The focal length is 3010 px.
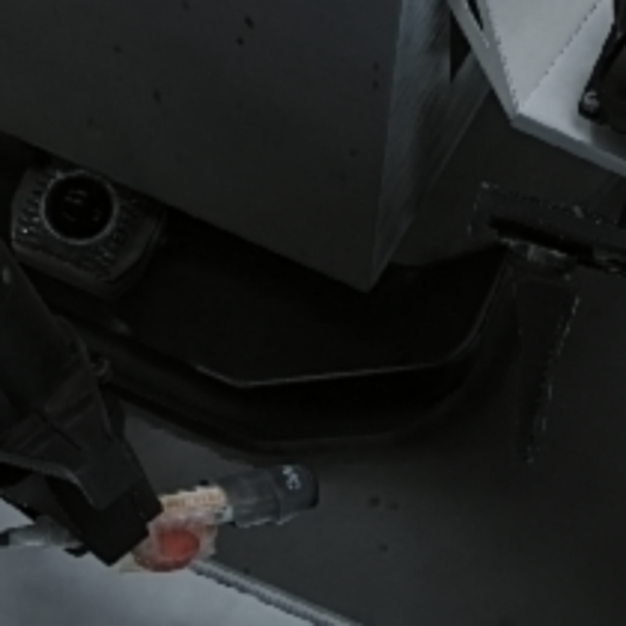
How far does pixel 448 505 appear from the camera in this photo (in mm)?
2032

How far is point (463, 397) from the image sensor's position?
2050mm

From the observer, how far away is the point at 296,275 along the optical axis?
1.96m

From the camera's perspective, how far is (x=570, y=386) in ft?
6.75

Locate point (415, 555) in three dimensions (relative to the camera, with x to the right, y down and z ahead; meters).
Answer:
(0.069, 0.163, 2.023)

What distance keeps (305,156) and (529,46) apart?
1.464ft

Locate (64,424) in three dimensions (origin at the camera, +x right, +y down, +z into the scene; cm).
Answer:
(-8.8, 4.0, 107.4)

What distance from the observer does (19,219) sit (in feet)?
6.20

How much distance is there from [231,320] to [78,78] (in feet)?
0.73

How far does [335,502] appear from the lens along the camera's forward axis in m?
2.03

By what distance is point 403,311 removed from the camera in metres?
1.96

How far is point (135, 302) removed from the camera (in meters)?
1.95

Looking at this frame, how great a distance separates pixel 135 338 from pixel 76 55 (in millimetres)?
235
